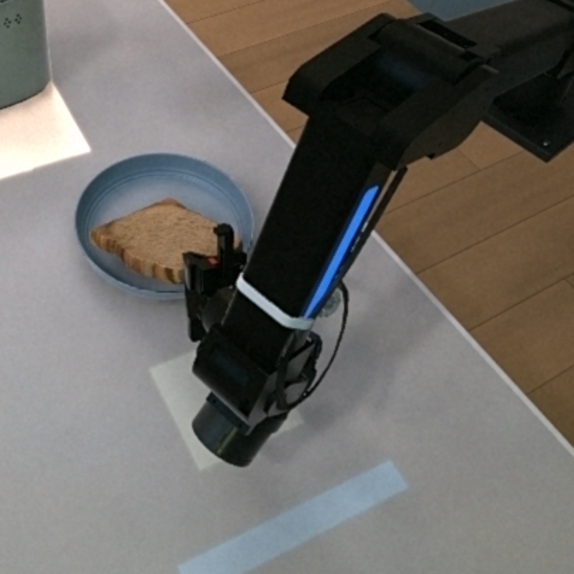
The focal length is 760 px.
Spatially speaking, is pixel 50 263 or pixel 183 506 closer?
pixel 183 506

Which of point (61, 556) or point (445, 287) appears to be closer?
point (61, 556)

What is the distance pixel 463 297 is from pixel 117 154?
1.128 m

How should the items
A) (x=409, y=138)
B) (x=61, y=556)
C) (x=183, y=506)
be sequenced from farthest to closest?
(x=183, y=506) > (x=61, y=556) > (x=409, y=138)

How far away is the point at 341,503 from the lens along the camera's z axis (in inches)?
29.82

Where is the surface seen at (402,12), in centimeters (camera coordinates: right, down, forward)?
(37.8, -90.3, 250.3)

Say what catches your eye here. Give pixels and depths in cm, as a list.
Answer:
- brown bread slice [138, 239]: 81.2 cm

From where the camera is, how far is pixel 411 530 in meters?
0.756

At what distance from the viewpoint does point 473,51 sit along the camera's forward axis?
488mm

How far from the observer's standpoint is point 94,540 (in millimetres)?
695

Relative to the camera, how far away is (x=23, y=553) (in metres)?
0.677

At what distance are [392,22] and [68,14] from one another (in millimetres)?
772

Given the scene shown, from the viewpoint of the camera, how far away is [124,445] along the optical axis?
74.9 cm

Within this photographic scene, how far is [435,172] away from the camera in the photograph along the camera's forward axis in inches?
82.69

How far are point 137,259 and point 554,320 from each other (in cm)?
135.0

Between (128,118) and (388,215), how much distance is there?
1.093m

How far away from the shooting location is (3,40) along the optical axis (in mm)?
881

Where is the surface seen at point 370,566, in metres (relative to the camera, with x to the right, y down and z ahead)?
(0.072, 0.250, 0.730)
